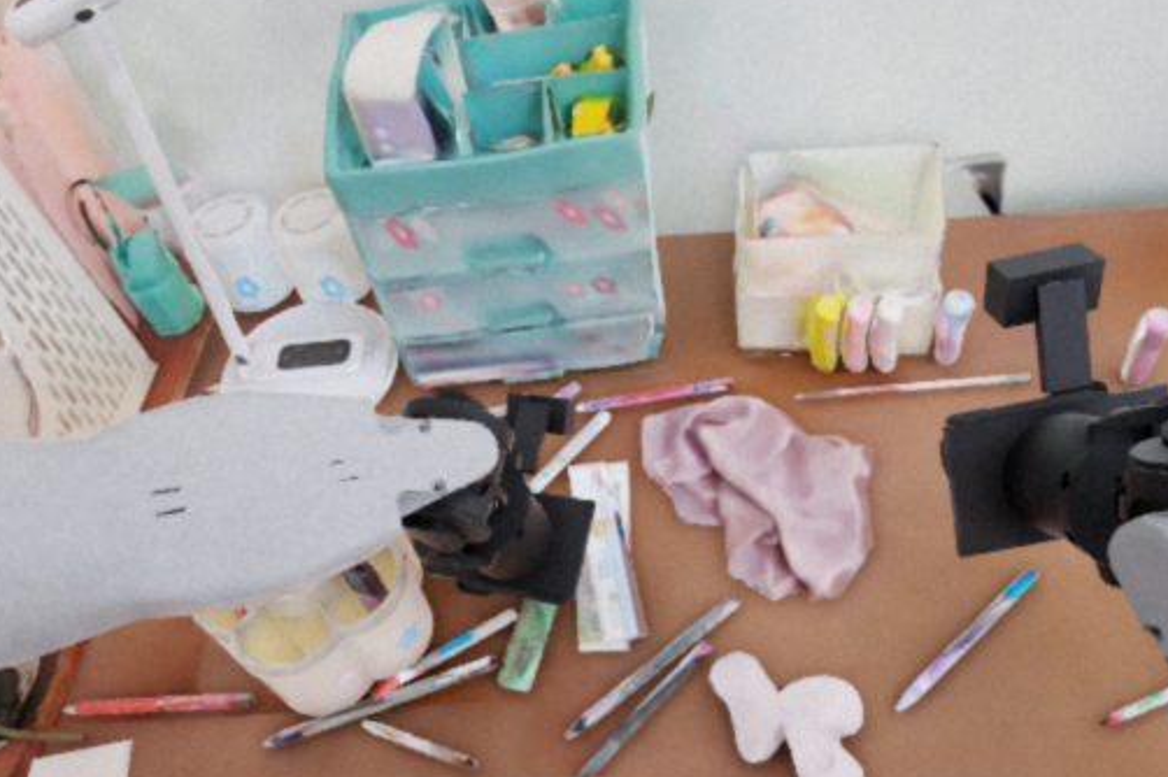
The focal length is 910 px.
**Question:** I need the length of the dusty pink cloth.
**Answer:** 19.3 cm.

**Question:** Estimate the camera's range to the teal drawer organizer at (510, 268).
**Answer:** 72.0 cm.

